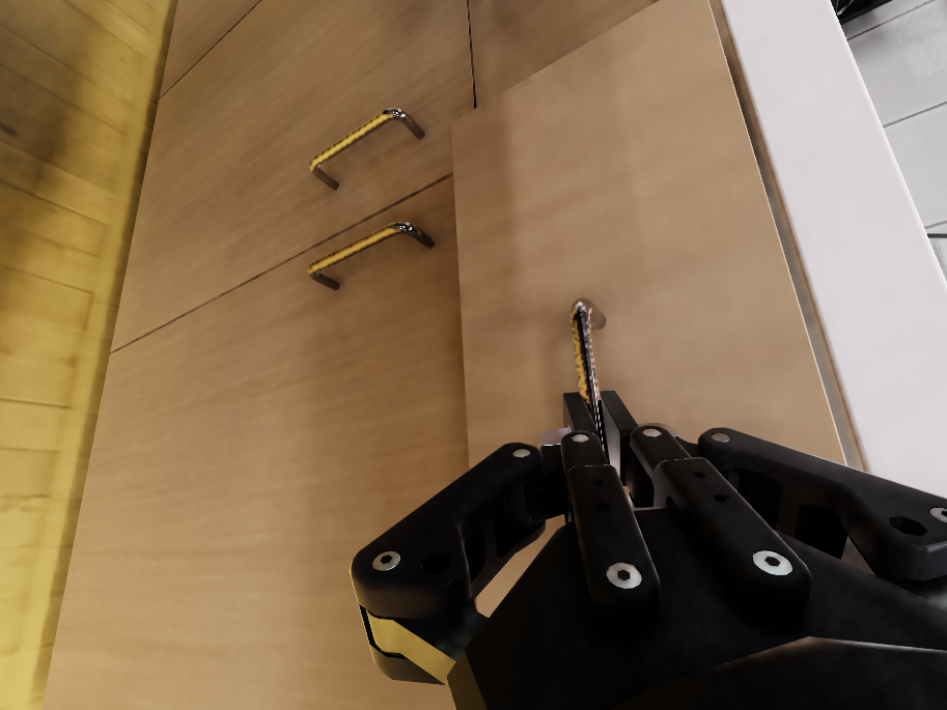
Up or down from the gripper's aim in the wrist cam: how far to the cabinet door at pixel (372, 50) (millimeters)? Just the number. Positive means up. +230
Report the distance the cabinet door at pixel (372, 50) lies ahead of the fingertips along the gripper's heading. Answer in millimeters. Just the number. 349
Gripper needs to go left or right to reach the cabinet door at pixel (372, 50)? left
